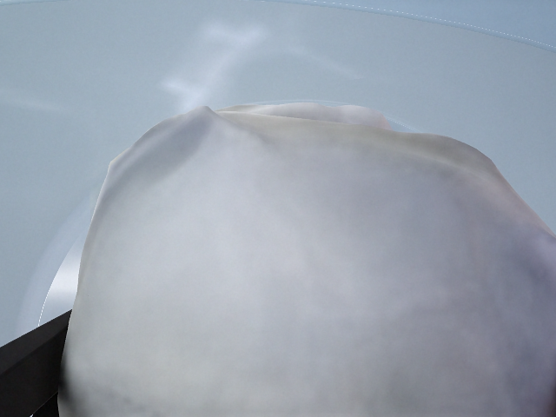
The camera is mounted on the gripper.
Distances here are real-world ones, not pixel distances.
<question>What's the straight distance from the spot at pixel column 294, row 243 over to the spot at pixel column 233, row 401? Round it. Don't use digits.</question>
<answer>Two centimetres</answer>
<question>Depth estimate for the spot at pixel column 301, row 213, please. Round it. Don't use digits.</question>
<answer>Eight centimetres</answer>
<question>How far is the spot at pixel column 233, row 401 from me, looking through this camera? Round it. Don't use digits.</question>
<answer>Eight centimetres</answer>
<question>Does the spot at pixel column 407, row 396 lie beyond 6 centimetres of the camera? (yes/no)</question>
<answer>Yes</answer>
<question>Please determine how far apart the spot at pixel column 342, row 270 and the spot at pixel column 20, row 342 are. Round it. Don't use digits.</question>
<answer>Five centimetres</answer>
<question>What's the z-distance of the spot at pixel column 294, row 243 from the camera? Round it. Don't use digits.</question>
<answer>Eight centimetres</answer>
